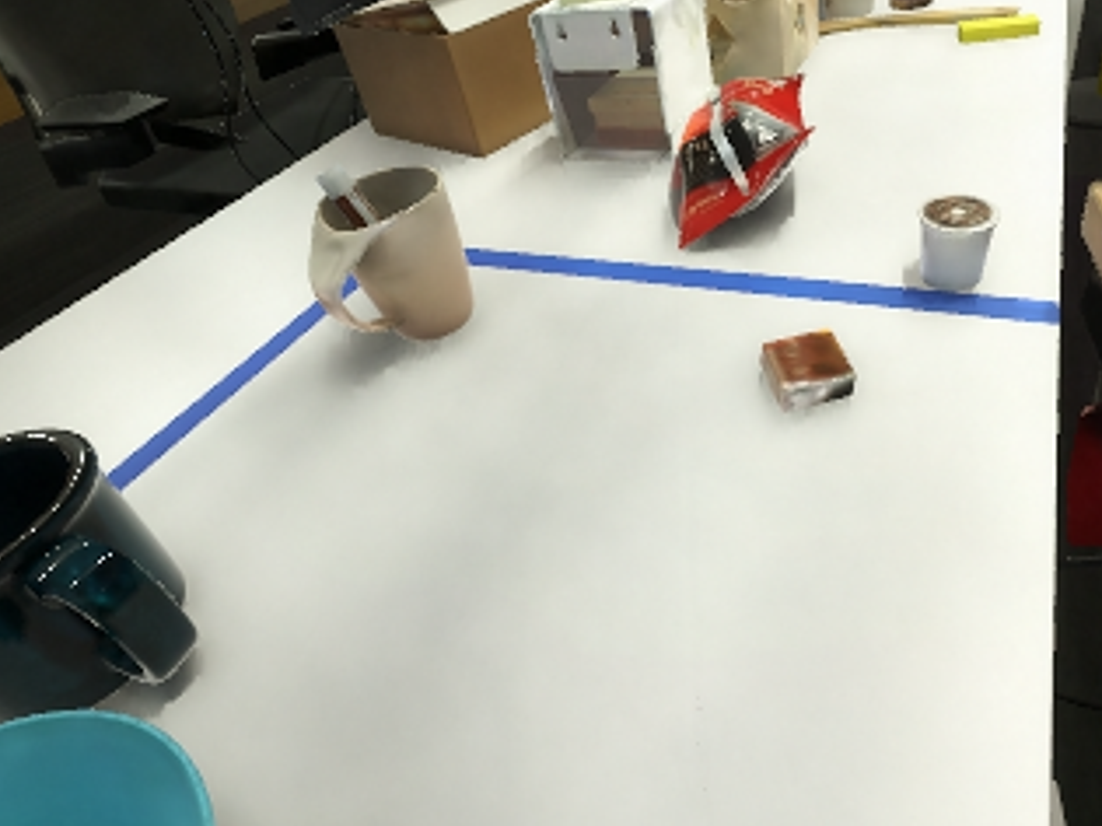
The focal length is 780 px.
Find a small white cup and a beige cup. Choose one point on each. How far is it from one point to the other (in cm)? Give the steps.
Small white cup: at (960, 250), depth ~ 47.0 cm
Beige cup: at (414, 253), depth ~ 48.2 cm
Gap in the image plane ~ 33.3 cm
Depth gap = 48.2 - 47.0 = 1.2 cm
Straight-line distance = sqrt(gap in the image plane**2 + depth gap**2) = sqrt(33.3**2 + 1.2**2) = 33.3 cm
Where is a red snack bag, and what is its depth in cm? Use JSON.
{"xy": [725, 169], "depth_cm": 56.6}
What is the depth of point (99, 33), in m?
1.46
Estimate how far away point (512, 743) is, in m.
0.30
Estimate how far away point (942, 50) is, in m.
0.83
